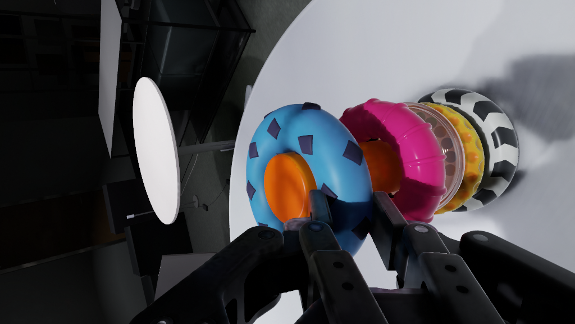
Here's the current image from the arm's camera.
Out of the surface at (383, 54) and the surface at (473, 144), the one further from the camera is the surface at (383, 54).
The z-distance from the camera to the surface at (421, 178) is 196 millimetres.
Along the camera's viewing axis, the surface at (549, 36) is 235 millimetres out.
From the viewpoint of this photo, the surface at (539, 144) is 250 millimetres away.
